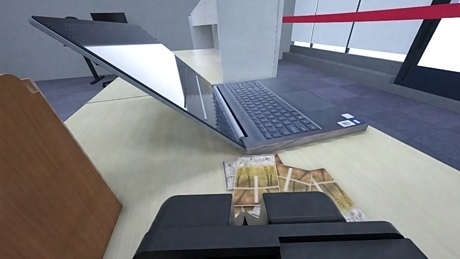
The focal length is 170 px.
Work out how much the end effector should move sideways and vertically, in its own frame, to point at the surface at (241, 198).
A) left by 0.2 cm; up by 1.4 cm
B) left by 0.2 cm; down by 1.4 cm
B
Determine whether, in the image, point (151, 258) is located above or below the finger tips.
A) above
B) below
B
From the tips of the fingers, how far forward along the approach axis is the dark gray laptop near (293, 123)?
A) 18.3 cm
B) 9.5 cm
A
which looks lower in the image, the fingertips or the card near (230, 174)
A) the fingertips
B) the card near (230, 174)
A
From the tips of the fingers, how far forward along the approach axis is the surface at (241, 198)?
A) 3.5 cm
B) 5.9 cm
A
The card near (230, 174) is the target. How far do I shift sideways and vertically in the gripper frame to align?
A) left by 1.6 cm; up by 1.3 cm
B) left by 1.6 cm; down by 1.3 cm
B
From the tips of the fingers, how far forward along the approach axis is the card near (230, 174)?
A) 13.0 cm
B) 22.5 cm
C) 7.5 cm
C
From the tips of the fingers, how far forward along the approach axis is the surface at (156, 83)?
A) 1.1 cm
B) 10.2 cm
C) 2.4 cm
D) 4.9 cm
B
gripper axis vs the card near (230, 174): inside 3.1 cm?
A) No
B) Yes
B
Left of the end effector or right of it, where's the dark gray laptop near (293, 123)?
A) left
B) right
B
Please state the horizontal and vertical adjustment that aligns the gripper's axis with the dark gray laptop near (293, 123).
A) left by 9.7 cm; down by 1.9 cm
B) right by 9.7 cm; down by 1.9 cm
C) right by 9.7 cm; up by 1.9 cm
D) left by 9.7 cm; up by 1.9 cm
C
